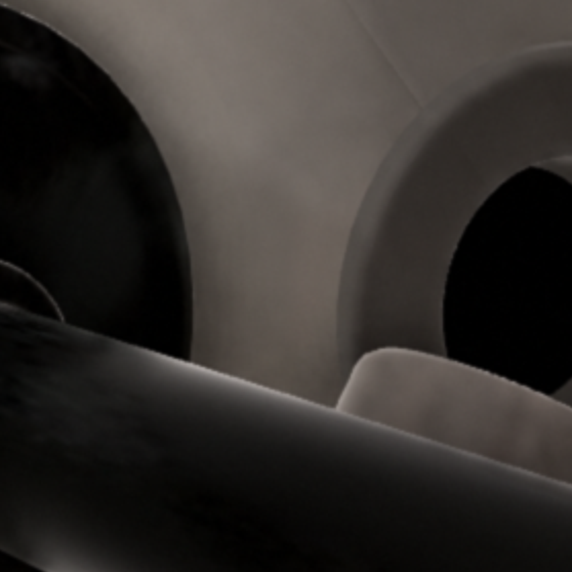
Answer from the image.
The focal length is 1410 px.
Let me know the depth of point (521, 290). [inches]
6.4 in
Tell me how far into the scene point (216, 419) sits, measured from the camera. [inches]
2.7 in
Looking at this photo, is point (353, 384) or point (44, 363) farther from where the picture was taken?
Point (353, 384)
distance camera point (140, 50)
[inches]
4.3 in
